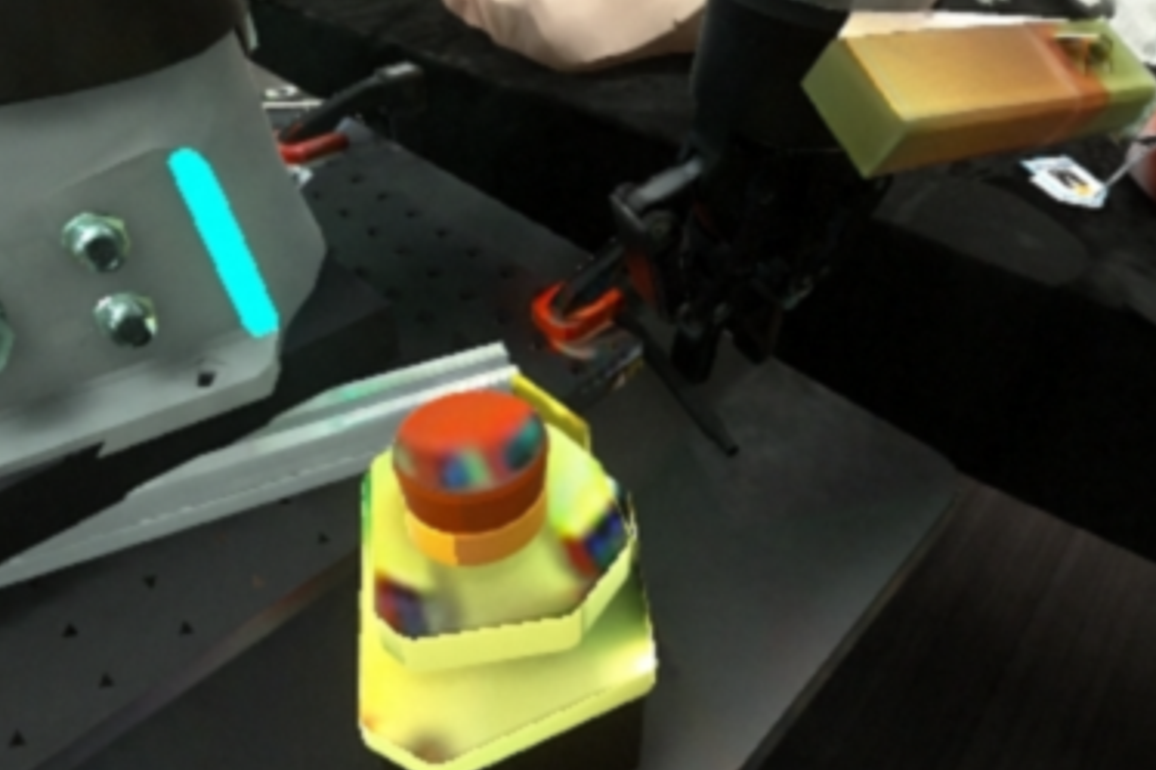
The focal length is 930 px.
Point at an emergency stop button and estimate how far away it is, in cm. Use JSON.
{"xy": [527, 595], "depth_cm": 24.7}
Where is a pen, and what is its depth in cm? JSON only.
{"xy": [706, 412], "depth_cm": 40.5}
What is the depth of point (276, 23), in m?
0.682
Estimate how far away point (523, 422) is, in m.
0.254
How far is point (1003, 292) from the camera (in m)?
0.468
